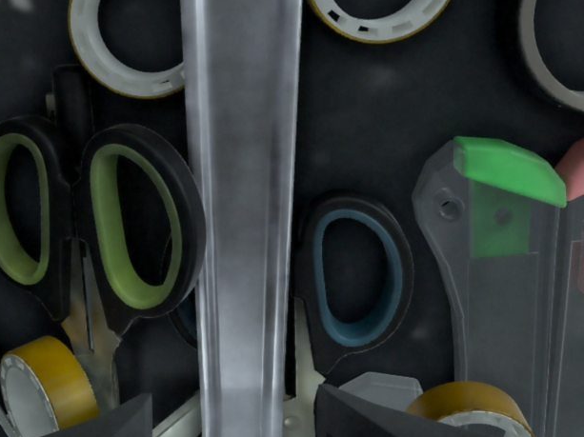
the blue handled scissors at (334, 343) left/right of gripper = right
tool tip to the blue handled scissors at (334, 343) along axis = 0.008m
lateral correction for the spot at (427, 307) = right
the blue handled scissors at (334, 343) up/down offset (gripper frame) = up 0.016m
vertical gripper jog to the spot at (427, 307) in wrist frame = up 0.024m
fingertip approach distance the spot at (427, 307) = 0.014m
